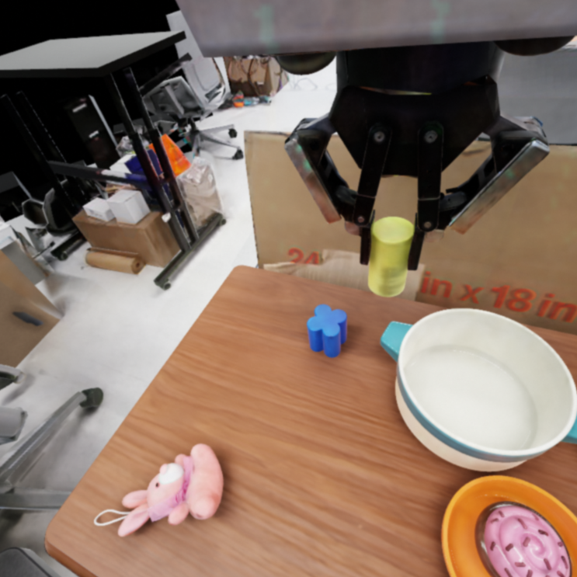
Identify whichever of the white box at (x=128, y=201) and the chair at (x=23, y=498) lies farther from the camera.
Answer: The white box.
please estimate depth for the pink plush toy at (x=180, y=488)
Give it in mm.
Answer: 260 mm.
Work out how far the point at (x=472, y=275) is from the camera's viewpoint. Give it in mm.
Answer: 373 mm.
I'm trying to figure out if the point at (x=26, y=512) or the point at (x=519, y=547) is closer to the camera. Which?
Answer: The point at (x=519, y=547).
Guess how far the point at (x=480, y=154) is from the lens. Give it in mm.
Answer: 304 mm.
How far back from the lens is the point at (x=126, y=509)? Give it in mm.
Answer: 278 mm.
